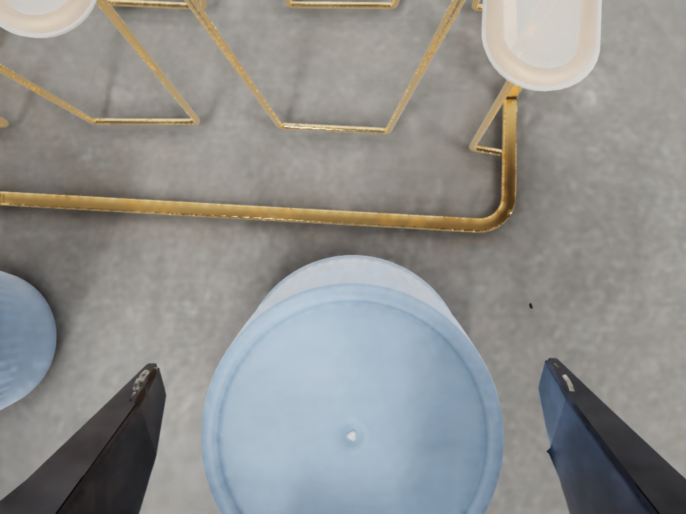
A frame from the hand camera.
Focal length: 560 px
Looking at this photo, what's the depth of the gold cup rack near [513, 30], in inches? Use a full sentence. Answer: Relative to the camera, the gold cup rack near [513, 30] sits at a depth of 3.5 in.
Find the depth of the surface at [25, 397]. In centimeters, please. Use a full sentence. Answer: Looking through the camera, the surface at [25, 397] is about 23.0 cm away.
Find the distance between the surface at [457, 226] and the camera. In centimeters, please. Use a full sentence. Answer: Measured from the camera, the surface at [457, 226] is 23.0 cm away.
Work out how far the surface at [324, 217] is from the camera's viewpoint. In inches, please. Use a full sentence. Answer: The surface at [324, 217] sits 9.1 in from the camera.
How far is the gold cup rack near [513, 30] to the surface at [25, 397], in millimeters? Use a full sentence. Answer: The gold cup rack near [513, 30] and the surface at [25, 397] are 232 mm apart.
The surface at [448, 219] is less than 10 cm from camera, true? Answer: no
